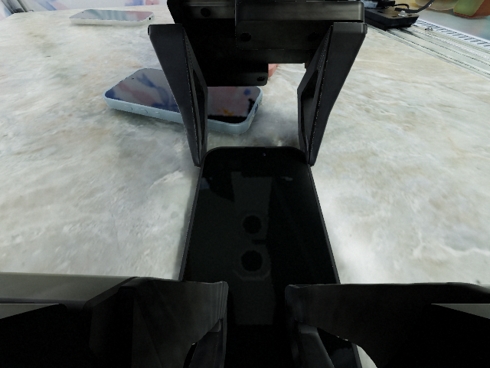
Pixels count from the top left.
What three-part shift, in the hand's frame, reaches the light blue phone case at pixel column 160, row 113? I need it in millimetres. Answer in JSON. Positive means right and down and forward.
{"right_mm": -82, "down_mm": -124, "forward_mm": 80}
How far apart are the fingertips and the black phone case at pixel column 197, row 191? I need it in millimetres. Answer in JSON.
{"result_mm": 68}
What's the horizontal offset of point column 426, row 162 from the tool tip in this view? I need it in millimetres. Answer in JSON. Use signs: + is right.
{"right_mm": 135}
